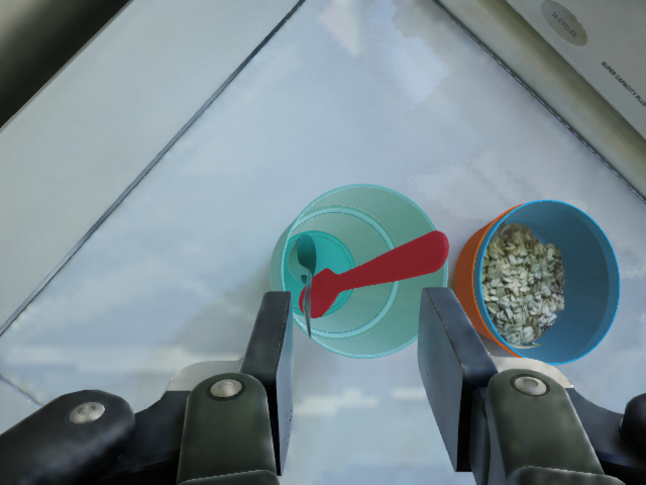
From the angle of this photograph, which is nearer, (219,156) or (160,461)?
(160,461)

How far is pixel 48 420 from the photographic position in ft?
0.226

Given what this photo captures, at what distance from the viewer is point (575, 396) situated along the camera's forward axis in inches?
3.25

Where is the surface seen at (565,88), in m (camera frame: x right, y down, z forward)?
(0.216, -0.137, 0.450)

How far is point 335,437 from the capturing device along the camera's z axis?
0.381m

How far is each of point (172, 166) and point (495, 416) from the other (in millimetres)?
339

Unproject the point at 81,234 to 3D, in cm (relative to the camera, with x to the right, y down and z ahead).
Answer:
(-17.0, -0.5, 35.6)

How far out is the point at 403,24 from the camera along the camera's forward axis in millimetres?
420

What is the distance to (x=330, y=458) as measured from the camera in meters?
0.380

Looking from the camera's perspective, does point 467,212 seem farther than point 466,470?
Yes

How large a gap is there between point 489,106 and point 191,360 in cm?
31.7

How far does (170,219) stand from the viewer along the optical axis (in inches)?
14.45

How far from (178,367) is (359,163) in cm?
20.4

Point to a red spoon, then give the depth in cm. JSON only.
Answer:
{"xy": [414, 253], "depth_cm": 25.9}

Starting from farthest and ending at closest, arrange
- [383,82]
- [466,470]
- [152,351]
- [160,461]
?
1. [383,82]
2. [152,351]
3. [466,470]
4. [160,461]

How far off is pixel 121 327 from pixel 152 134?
0.140 metres

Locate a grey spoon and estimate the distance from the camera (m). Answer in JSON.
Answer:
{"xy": [304, 261], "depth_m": 0.366}

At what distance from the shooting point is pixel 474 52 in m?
0.436

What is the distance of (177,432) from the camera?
7.5cm
